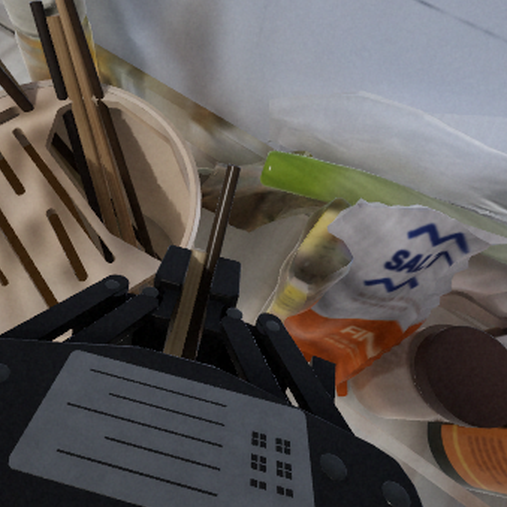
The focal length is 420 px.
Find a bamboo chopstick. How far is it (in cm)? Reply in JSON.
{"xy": [112, 177], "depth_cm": 26.3}
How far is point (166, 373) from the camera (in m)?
0.081
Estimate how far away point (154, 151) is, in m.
0.266
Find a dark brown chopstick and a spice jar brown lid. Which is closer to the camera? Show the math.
Dark brown chopstick: at (87, 57), depth: about 22.3 cm
Spice jar brown lid: at (415, 371), depth: about 26.3 cm
Depths: 22.3 < 26.3
Answer: dark brown chopstick
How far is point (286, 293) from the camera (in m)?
0.282
